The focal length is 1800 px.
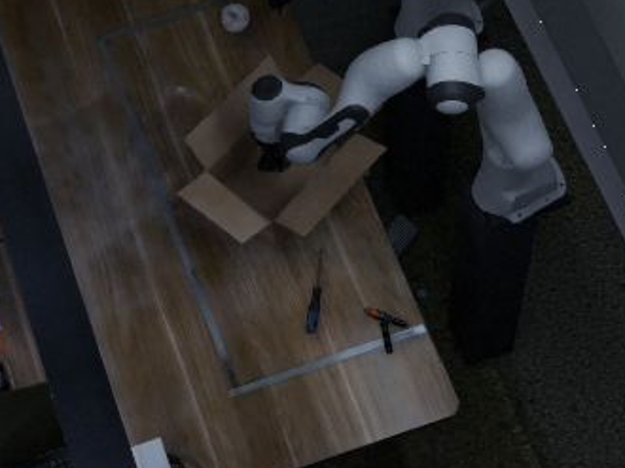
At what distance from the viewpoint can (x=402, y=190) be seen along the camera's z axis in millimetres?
5124

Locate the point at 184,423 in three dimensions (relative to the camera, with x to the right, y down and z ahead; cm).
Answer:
(-29.1, 43.0, 409.1)

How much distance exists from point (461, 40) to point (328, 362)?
2.835ft

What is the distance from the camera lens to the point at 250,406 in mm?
4106

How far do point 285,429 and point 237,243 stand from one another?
48.5cm

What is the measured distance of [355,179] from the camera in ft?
13.679

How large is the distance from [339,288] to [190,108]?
620 mm

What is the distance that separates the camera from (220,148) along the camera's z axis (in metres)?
4.240

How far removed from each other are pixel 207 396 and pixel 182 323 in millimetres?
195

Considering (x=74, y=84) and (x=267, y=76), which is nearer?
(x=267, y=76)

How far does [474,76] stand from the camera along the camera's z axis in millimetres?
3712

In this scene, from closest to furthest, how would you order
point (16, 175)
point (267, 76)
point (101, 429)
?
point (101, 429), point (16, 175), point (267, 76)

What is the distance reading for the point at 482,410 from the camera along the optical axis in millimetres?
5016

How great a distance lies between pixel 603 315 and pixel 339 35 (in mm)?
1145

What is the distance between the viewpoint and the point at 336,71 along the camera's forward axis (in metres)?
5.526

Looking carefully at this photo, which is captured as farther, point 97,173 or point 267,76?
point 97,173

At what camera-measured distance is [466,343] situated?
496.9cm

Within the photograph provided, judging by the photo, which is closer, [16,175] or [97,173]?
[16,175]

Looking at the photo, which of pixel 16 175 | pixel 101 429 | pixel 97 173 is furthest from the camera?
pixel 97 173

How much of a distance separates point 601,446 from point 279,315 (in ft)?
3.993

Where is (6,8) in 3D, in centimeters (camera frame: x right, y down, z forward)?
(-79.0, -58.2, 461.4)

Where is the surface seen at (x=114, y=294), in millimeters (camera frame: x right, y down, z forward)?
(-468, 143, 4240)

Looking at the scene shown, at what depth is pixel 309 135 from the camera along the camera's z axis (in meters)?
3.881
